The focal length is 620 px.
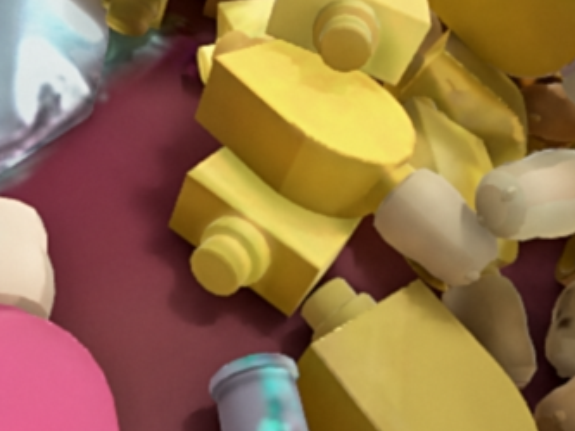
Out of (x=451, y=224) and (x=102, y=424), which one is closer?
(x=102, y=424)

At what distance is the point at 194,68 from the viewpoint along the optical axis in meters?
0.270

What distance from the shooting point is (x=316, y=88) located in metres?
0.195

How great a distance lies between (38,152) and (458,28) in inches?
6.85

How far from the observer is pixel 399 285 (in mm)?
225

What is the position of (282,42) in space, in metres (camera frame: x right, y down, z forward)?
(-0.001, -0.059, 0.207)

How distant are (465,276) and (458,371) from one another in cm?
2.7

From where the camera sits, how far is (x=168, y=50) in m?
0.271

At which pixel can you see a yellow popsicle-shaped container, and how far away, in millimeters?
(396, 356), 168 millimeters

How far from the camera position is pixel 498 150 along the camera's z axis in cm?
26.1

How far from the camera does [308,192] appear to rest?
0.620 feet

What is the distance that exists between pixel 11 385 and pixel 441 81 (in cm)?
19.3

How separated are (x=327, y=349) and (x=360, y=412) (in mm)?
18

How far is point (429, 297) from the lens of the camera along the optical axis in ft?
0.615

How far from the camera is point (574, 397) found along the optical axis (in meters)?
0.182

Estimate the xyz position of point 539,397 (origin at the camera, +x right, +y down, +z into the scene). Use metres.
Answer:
(0.088, 0.063, 0.213)
